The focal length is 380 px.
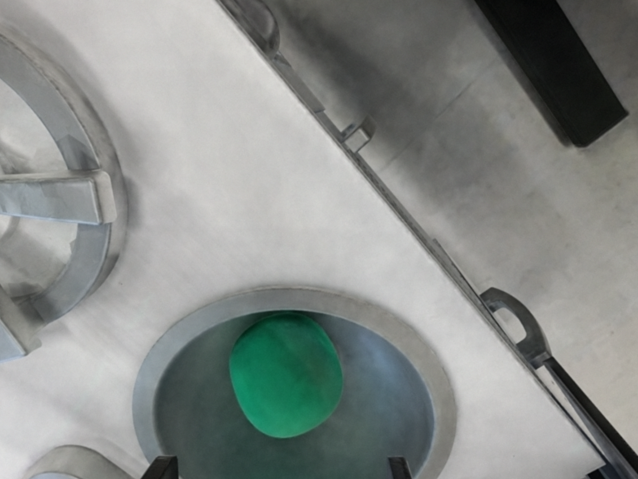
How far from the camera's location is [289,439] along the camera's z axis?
9.97 inches

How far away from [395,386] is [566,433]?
91 mm

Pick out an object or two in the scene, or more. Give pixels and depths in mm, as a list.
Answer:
- green plush [294, 391]: 192 mm

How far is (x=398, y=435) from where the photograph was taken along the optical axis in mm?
224

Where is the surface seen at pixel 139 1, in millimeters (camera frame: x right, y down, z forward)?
(-62, -83, 137)

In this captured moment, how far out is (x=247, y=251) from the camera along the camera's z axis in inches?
6.52

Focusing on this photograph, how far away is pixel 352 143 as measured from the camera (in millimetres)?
266

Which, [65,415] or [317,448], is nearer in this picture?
[65,415]

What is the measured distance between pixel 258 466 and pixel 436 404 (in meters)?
0.129

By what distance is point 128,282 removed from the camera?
0.173 m

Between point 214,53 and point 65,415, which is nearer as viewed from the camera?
point 214,53

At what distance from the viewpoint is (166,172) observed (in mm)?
156

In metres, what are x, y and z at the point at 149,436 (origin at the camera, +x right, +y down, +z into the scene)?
(-0.088, 0.103, 0.199)

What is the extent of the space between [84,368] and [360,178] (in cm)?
16.3

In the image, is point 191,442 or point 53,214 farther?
point 191,442

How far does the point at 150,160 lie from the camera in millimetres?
155

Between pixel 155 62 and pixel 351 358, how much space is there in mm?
195

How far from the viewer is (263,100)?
0.145 m
